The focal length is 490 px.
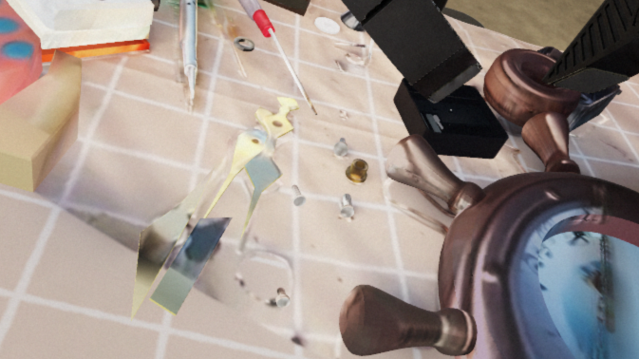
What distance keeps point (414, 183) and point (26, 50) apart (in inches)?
7.38

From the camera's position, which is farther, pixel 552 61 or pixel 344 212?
pixel 552 61

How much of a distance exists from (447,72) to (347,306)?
11.0 centimetres

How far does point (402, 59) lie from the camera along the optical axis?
200 millimetres

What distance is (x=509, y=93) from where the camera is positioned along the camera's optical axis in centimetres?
31.2

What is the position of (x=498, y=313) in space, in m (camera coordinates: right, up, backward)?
(0.069, -0.052, -0.188)

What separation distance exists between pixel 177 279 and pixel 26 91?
101 millimetres

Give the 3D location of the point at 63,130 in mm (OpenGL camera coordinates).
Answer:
(-104, 20, -198)

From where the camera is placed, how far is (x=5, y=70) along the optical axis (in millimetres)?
200

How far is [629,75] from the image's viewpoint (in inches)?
9.04

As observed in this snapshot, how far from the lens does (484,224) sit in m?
0.223

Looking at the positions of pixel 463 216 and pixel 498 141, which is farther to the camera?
pixel 498 141

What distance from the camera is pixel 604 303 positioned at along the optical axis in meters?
0.226

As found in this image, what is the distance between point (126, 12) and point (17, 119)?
94 millimetres

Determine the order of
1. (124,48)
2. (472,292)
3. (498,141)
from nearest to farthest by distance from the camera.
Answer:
(472,292), (124,48), (498,141)

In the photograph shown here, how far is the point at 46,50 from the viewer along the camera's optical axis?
24.4cm

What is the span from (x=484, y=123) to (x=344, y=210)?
0.433ft

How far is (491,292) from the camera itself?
0.195 metres

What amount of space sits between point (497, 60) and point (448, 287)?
0.596 feet

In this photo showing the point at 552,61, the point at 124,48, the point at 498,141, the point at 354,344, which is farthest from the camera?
the point at 552,61

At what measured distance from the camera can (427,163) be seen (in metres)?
0.245

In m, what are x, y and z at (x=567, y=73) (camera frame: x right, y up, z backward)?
(0.111, 0.047, -0.231)

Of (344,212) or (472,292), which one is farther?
(344,212)
